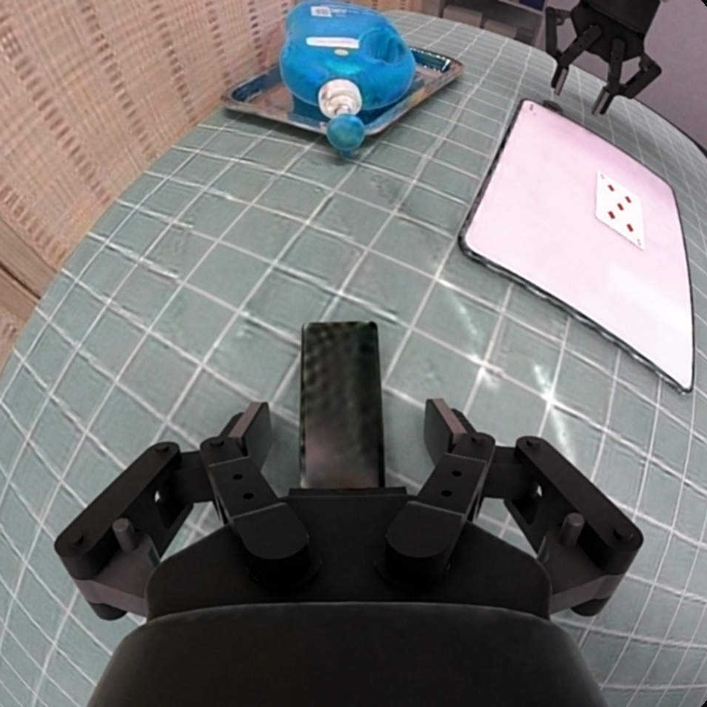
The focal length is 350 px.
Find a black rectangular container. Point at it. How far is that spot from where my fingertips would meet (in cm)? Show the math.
Where the fingertips would meet: at (347, 420), depth: about 15.3 cm
Black rectangular container: at (336, 421), depth: about 14.1 cm
Ahead = object depth - fingertip depth = 14.1 - 15.3 = -1.2 cm
Right of the fingertips: about -0.5 cm
Down from the fingertips: about -0.2 cm
Total distance = sqrt(ahead^2 + right^2 + down^2) = sqrt((-1.2)^2 + (-0.5)^2 + (-0.2)^2) = 1.3 cm
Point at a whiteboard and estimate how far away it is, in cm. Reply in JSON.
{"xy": [549, 223], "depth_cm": 22.0}
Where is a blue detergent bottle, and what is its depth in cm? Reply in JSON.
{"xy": [350, 75], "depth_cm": 22.5}
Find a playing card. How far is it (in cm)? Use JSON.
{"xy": [610, 197], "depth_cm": 23.5}
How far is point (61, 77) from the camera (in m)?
0.146
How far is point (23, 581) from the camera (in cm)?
13.4
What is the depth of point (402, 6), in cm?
52.4
